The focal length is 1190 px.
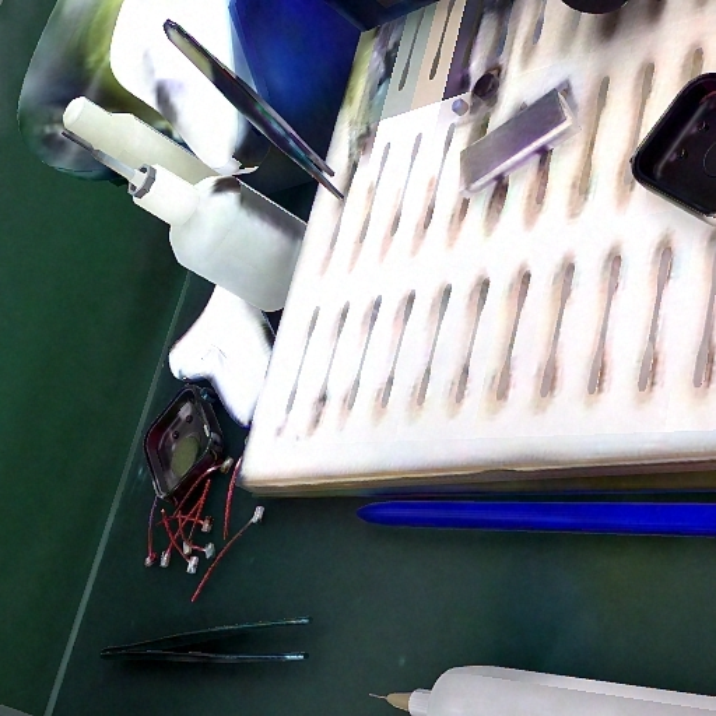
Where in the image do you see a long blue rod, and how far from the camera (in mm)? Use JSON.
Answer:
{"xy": [506, 513], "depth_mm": 341}

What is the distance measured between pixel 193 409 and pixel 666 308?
23.4cm

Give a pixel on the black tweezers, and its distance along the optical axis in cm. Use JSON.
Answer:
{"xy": [147, 648], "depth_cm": 44.5}

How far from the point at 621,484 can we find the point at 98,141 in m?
0.25

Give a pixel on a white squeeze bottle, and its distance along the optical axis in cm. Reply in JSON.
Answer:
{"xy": [237, 235], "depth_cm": 45.0}

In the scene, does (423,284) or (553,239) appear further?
(423,284)

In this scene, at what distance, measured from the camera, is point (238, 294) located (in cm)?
47.4

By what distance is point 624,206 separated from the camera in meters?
0.35

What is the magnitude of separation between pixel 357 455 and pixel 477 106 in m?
0.13

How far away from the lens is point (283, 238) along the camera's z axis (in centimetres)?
46.3

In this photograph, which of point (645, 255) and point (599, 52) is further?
point (599, 52)

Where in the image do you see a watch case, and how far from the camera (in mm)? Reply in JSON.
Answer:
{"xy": [172, 448], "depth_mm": 497}

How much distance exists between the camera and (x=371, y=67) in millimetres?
485

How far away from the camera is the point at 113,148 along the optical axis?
465 mm

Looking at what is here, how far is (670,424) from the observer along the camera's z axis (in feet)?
1.01

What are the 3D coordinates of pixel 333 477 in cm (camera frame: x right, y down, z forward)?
(-0.8, 4.0, 39.6)

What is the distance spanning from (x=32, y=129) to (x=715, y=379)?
0.35m

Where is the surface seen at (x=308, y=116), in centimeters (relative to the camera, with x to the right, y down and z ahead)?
(-2.0, -9.7, 48.1)

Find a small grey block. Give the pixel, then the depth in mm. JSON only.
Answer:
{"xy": [557, 123], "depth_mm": 379}

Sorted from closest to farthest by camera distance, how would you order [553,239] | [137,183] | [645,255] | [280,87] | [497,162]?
[645,255]
[553,239]
[497,162]
[137,183]
[280,87]

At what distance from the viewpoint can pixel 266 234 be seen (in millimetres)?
458

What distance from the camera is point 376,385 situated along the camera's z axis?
39.9cm
